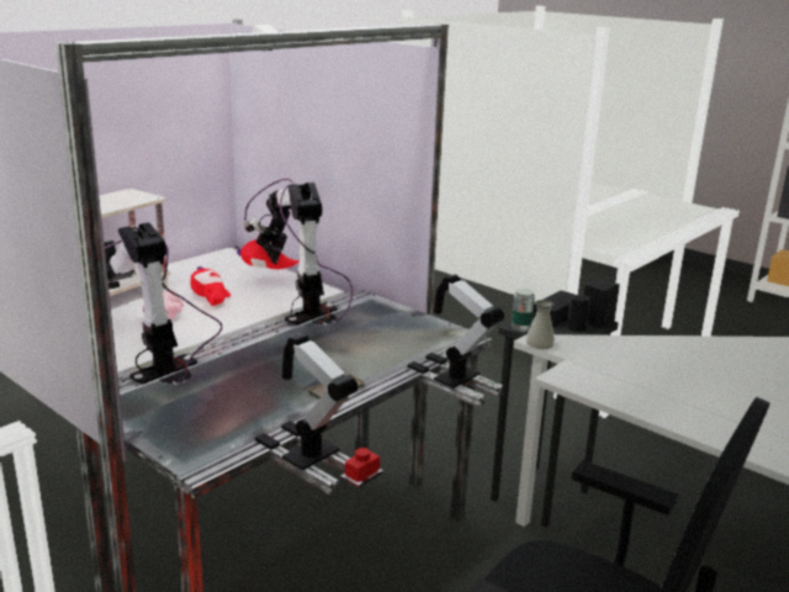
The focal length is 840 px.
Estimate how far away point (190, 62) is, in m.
3.256
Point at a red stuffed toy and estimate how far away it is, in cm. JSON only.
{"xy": [258, 253], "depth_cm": 316.1}
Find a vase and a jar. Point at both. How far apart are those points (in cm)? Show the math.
Vase: at (541, 334), depth ≈ 280.8 cm
Jar: at (524, 304), depth ≈ 290.4 cm
Offset in the image plane ≈ 11.1 cm
Depth offset = 290.4 − 280.8 = 9.6 cm
Distance = √(offset in the image plane² + depth offset²) = √(11.1² + 9.6²) = 14.7 cm
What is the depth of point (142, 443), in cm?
216.6
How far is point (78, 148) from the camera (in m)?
1.862
